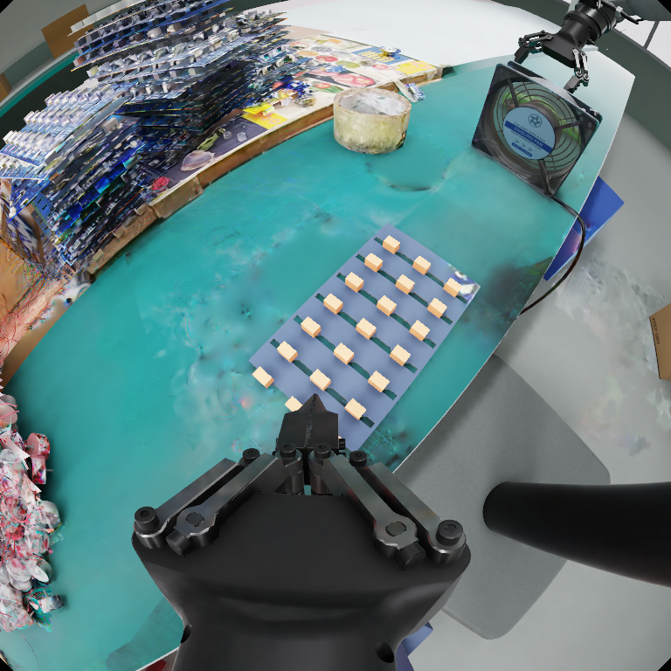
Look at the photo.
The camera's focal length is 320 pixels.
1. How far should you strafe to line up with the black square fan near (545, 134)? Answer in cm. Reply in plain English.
To be in line with the black square fan near (545, 134), the fingertips should slide 23.2 centimeters to the right.
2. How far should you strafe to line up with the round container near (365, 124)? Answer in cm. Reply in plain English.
To be in line with the round container, the fingertips should slide 4.1 centimeters to the right.
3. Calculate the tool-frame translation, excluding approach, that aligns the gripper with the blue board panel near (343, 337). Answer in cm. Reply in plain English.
The sideways and vertical offset from the gripper's axis to the blue board panel near (343, 337) is 1.7 centimeters to the right and 1.8 centimeters up.
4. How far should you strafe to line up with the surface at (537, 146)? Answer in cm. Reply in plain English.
To be in line with the surface at (537, 146), the fingertips should slide 23.1 centimeters to the right.
